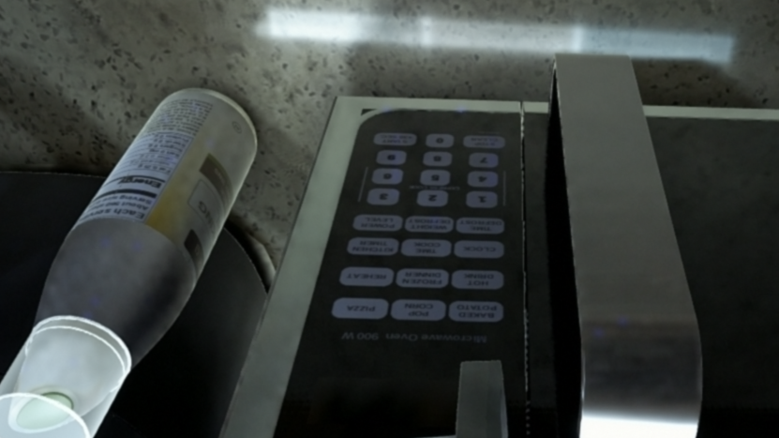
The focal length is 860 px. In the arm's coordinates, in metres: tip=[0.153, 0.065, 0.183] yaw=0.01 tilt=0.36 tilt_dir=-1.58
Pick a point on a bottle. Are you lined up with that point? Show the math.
Bottle: at (157, 189)
Going straight down, the gripper lands: above the image
Offset right in the image ≈ -0.175 m
Offset up in the image ≈ -0.073 m
Image right, in the arm's axes = (cos(yaw), sin(yaw)) = (cos(0.01), sin(0.01)) = (1.000, 0.010)
Image up, in the arm's axes = (-sin(yaw), cos(yaw)) = (-0.010, 1.000)
Move = offset right · image right + offset up · image up = -0.175 · (1.000, 0.010) + (-0.073) · (-0.010, 1.000) = (-0.174, -0.075) m
Goal = tip + move = (0.153, 0.065) + (-0.174, -0.075) = (-0.021, -0.010) m
Length of the move = √((-0.174)² + (-0.075)²) = 0.189 m
Lined up (within 0.02 m)? 0.189 ≥ 0.02, so no
